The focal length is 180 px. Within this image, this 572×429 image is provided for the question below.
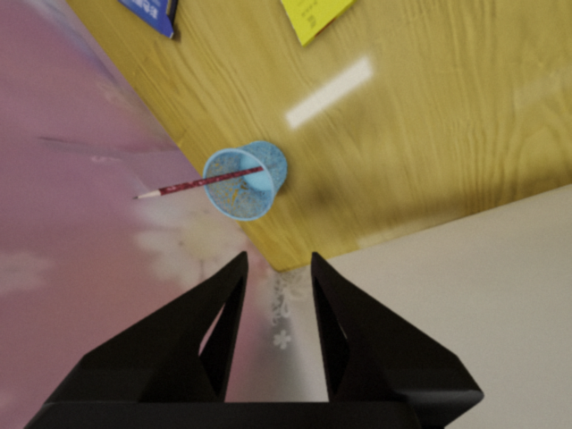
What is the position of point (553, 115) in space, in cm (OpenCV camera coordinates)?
(30.6, -11.3, 20.4)

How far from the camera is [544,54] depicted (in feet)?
0.605

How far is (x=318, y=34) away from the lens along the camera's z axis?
0.684 ft

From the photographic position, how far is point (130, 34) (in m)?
0.247

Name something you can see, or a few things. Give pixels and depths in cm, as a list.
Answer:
- blue pencil cup [261,180]: 30.9 cm
- red pencil [164,191]: 18.2 cm

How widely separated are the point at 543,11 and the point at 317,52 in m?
0.214

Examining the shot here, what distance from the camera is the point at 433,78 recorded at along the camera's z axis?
0.209m

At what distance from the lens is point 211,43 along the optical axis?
234mm

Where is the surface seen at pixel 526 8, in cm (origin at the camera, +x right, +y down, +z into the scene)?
(23.3, -19.9, 17.3)

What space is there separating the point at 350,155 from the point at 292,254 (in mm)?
221

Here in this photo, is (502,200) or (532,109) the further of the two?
(502,200)

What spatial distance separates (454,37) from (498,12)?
36 mm

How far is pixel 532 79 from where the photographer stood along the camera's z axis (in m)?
0.194

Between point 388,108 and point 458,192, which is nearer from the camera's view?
point 388,108

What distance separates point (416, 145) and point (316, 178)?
5.55 inches

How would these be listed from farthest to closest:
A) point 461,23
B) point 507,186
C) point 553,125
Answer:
point 507,186
point 553,125
point 461,23

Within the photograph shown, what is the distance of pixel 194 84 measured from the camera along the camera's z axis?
261mm

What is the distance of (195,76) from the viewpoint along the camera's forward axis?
25.6 centimetres
